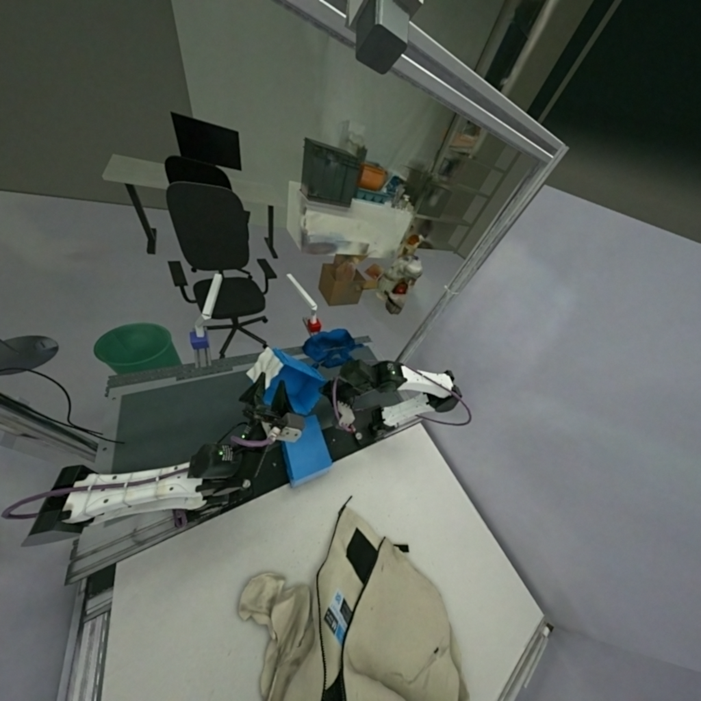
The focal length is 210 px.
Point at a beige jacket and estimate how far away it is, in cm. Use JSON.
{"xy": [351, 643], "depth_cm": 53.0}
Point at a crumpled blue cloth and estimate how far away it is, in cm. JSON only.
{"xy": [320, 343], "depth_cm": 114.9}
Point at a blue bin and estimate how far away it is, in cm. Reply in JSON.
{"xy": [316, 459], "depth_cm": 71.4}
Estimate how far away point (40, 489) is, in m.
0.484
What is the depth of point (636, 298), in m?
0.456
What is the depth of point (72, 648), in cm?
46.5
